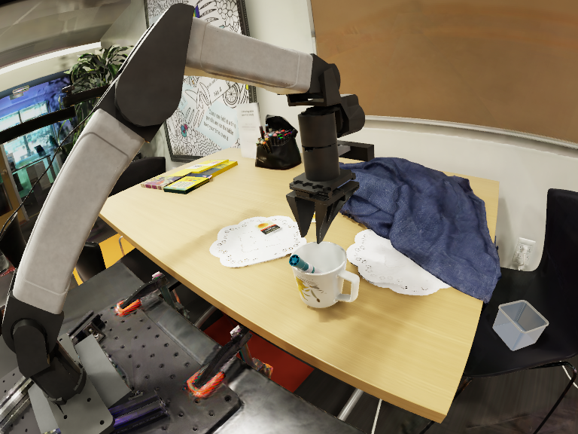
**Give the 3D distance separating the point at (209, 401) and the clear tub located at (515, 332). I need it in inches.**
29.9 in.

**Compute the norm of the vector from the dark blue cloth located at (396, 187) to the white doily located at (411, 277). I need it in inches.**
10.3 in.

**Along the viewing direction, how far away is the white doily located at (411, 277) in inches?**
20.6 in.

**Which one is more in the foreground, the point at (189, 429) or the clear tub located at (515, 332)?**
The point at (189, 429).

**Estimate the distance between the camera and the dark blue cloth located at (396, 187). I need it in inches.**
27.5 in.

